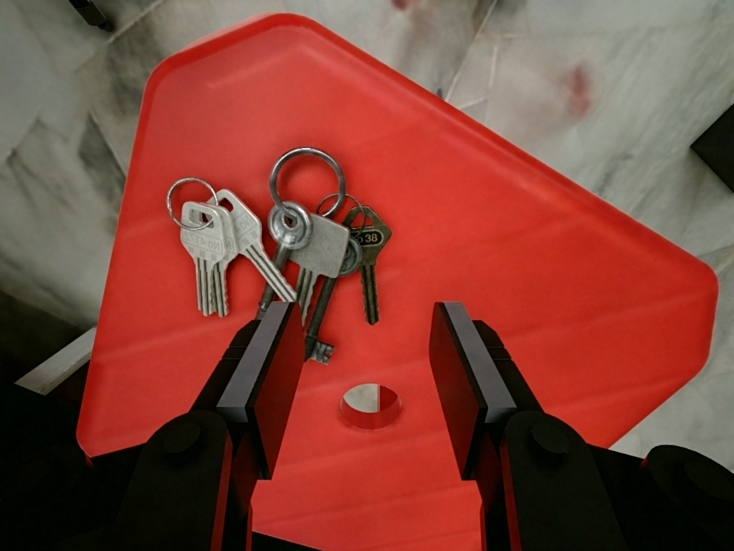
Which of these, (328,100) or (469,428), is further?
(328,100)

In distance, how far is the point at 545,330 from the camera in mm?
147

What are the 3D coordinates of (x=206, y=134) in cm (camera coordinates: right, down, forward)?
(-5.7, -5.0, 11.3)

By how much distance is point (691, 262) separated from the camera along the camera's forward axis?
0.134 meters

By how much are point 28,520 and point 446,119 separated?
0.432ft

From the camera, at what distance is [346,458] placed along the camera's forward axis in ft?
0.601

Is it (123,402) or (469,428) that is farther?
(123,402)

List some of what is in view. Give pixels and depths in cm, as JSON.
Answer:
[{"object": "keys", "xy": [318, 234], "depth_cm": 12.2}]

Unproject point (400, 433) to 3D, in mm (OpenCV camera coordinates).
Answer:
(18, 87, 175)

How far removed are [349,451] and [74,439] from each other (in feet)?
1.565

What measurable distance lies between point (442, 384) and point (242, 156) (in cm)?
10.3

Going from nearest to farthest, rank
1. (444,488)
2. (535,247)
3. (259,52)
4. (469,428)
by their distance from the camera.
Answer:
(469,428)
(259,52)
(535,247)
(444,488)

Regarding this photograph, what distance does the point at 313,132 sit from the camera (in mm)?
113

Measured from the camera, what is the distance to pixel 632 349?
5.97 inches

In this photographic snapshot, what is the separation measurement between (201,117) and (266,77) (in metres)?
0.027

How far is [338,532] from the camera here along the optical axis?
21.3 centimetres

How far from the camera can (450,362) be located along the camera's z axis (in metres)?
0.073

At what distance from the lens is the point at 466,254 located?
13.2 cm
